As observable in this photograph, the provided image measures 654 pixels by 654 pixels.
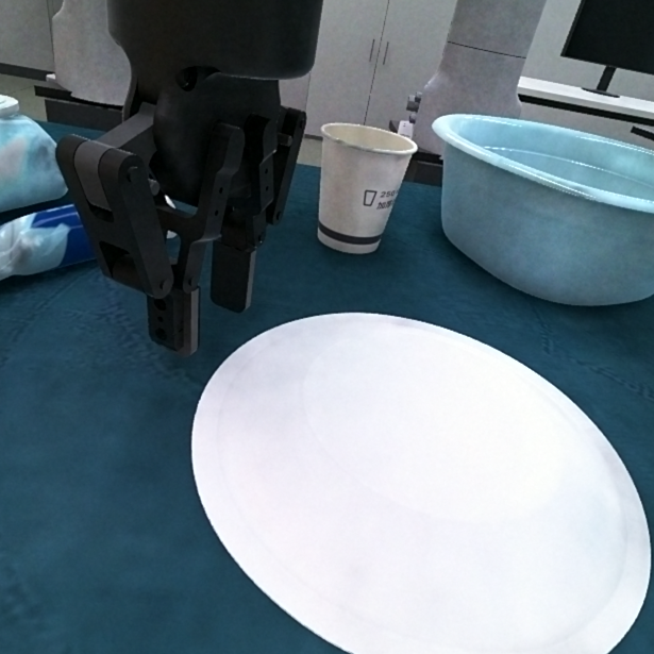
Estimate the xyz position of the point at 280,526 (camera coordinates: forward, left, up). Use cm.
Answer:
(17.7, 1.7, -7.2)

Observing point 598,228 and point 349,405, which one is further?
point 598,228

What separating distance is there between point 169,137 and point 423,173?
0.585 m

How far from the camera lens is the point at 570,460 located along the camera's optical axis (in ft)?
0.701

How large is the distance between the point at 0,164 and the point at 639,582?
1.359 ft

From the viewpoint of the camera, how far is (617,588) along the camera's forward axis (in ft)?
0.604

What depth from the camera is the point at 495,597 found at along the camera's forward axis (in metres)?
0.165

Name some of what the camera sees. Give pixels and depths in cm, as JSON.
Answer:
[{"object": "white round plate", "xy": [348, 504], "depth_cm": 17.8}, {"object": "blue basin", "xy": [614, 202], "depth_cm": 29.8}, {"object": "paper cup", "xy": [349, 211], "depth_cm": 37.1}]

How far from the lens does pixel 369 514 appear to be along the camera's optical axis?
0.577ft

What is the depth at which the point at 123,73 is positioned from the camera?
0.627 m

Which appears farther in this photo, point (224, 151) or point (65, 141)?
point (224, 151)

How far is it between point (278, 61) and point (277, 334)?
152 mm

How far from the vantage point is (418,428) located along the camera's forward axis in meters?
0.212

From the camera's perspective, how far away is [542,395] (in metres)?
0.265

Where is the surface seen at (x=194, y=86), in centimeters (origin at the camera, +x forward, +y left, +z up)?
(16.4, 4.5, 8.1)

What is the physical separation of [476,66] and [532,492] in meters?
0.612

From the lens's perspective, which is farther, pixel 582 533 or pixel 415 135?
pixel 415 135

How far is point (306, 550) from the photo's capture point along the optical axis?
0.562 feet
